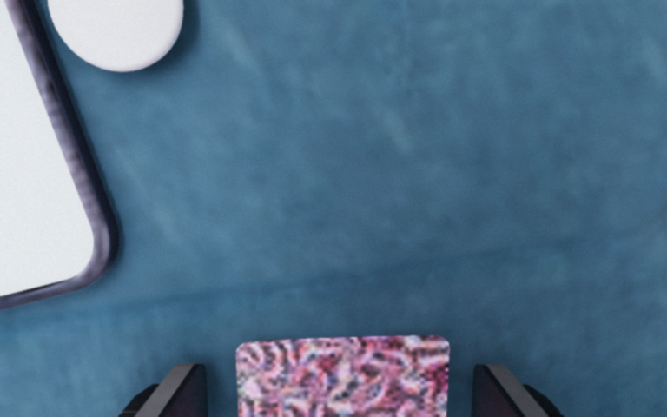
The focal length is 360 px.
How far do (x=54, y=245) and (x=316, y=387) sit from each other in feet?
0.261

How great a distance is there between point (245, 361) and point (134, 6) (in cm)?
9.1

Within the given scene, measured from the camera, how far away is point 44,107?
8.8 cm

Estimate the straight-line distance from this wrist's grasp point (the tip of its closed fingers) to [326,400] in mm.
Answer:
5

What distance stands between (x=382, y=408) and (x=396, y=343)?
0.067 ft

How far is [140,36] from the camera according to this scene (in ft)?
0.262

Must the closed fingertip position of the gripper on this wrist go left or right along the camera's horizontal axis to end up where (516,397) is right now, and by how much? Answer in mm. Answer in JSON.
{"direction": "right", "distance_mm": 40}

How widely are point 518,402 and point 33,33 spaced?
14.1cm

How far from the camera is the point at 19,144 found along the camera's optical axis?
0.089 m

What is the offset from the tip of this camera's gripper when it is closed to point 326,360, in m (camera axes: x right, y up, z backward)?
(-0.004, 0.009, 0.001)

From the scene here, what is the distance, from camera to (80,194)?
0.090 m

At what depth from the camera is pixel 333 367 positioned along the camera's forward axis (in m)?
0.102

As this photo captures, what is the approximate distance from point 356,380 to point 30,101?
0.111m

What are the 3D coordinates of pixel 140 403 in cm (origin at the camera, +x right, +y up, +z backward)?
(-4.6, -4.7, -8.6)

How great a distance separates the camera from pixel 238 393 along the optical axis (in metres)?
0.101

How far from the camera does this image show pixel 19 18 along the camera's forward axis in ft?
0.275

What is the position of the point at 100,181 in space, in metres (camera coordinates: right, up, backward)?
(-0.061, 0.007, -0.094)

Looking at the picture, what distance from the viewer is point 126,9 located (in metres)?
0.078

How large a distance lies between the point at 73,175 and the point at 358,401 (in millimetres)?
97

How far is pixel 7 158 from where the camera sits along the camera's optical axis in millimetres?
89

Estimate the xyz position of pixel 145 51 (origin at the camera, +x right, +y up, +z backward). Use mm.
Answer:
(-43, 36, -82)
